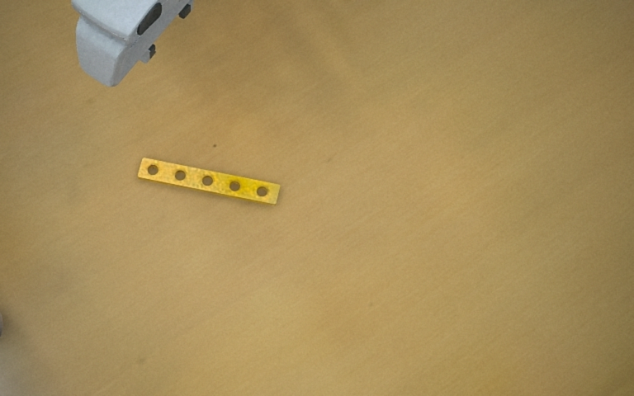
Straight-line distance, point [556, 305] to the yellow strip at pixel [222, 189]: 0.38 m.
In camera coordinates, point [556, 305] has a depth of 1.34 m.
The 3D distance between point [442, 181] and point [122, 274] comes to 0.36 m.
Along the camera's viewing axis, point [516, 223] is 1.37 m out.
From where the picture was taken, the yellow strip at pixel [222, 189] is about 1.35 m away.
Point [331, 243] appears at a camera distance of 1.34 m.
Point [0, 65] lies at a distance from point [516, 223] of about 0.59 m.
The camera sees point [0, 65] at a depth of 1.38 m.
